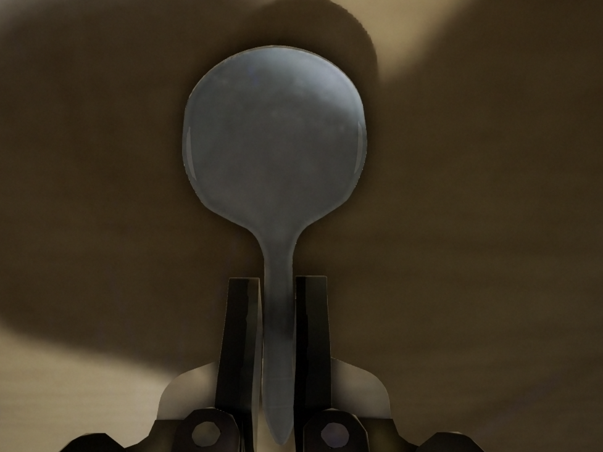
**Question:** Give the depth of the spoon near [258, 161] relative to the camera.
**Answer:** 11.9 centimeters

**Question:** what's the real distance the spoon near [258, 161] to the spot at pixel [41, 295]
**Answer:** 8.0 centimeters

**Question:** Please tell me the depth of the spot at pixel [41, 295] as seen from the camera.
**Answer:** 15.8 centimeters

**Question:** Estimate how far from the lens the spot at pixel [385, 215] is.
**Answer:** 14.1 centimeters

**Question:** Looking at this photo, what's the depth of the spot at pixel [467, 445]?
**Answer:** 10.1 centimeters

